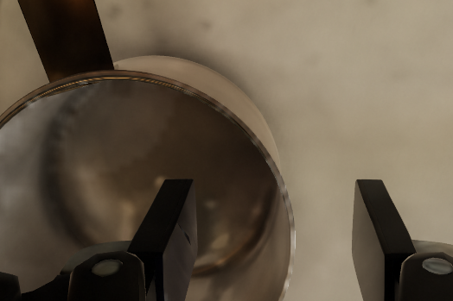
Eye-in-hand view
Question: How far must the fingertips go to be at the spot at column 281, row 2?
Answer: 64 mm.

